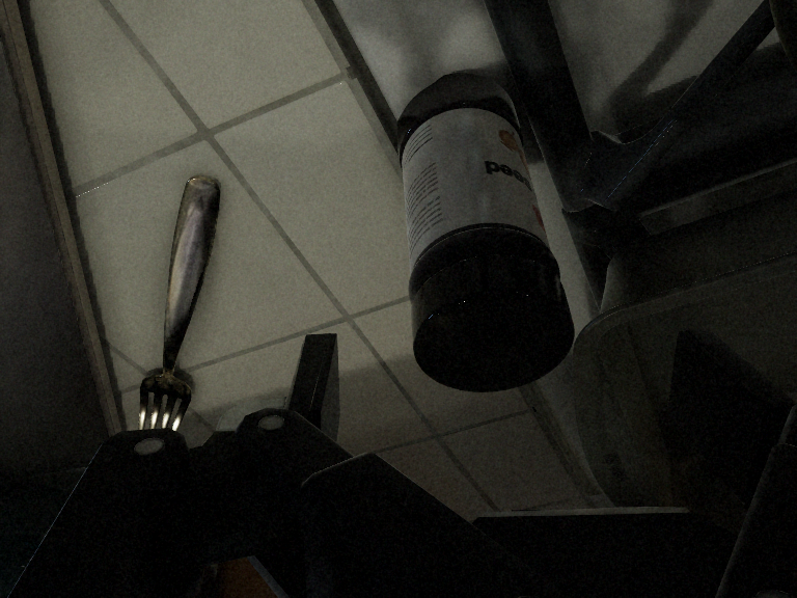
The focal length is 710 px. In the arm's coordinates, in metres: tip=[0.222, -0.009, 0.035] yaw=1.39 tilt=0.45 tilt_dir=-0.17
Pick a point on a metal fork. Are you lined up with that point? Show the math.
Metal fork: at (192, 254)
Spot straight below the gripper: (492, 308)
Gap right in the picture ≈ -0.107 m
Gap up in the picture ≈ -0.067 m, after correcting for the viewing angle (in raw pixels, the point is above the landing spot)
Picture right, in the arm's axes = (cos(yaw), sin(yaw)) = (cos(1.39), sin(1.39)) = (0.180, 0.984)
Picture up, in the arm's axes = (-sin(yaw), cos(yaw)) = (-0.984, 0.180)
Move = gap right × picture right + gap up × picture up = -0.107 × (0.180, 0.984) + (-0.067) × (-0.984, 0.180) = (0.047, -0.117) m
New position = tip + move = (0.222, -0.009) + (0.047, -0.117) = (0.269, -0.126) m
Length of the move = √(0.047² + (-0.117)²) = 0.126 m
Lined up (within 0.02 m)? 0.126 ≥ 0.02, so no
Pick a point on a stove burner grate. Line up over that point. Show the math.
Stove burner grate: at (745, 125)
Spot straight below the gripper: (492, 308)
Gap right in the picture ≈ 0.108 m
Gap up in the picture ≈ -0.013 m, after correcting for the viewing angle (in raw pixels, the point is above the landing spot)
Picture right, in the arm's axes = (cos(yaw), sin(yaw)) = (cos(1.39), sin(1.39)) = (0.180, 0.984)
Picture up, in the arm's axes = (-sin(yaw), cos(yaw)) = (-0.984, 0.180)
Move = gap right × picture right + gap up × picture up = 0.108 × (0.180, 0.984) + (-0.013) × (-0.984, 0.180) = (0.032, 0.104) m
New position = tip + move = (0.222, -0.009) + (0.032, 0.104) = (0.254, 0.095) m
Length of the move = √(0.032² + 0.104²) = 0.109 m
Lined up before moving (within 0.02 m)? 0.109 ≥ 0.02, so no
